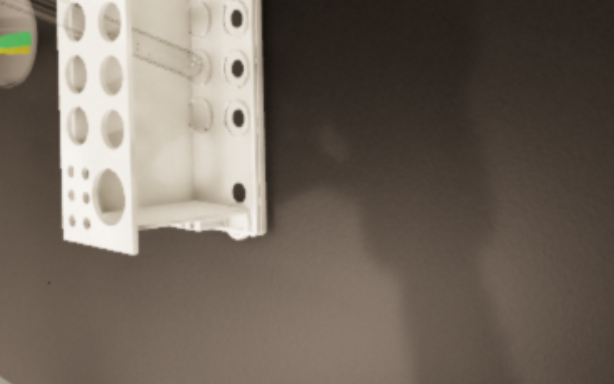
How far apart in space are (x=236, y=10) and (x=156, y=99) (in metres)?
0.074

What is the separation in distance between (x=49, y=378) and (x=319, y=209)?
1.101 ft

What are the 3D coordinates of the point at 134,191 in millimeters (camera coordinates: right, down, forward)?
(-95, 0, 704)

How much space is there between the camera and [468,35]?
650 millimetres

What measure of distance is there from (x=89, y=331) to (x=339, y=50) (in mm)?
328

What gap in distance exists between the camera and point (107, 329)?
909mm

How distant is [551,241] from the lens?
0.627m

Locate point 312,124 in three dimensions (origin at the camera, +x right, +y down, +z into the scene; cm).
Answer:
(0.3, -3.9, 73.7)

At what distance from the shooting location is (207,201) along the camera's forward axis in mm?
803

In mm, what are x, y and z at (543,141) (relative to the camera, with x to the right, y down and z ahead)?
(112, -24, 624)

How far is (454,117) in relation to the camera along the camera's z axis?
66.2 centimetres

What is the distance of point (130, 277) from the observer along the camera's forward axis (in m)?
0.882

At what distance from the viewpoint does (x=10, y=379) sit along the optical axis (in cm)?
101.6

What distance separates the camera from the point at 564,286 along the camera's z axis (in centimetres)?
62.5

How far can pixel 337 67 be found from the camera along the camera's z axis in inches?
28.25
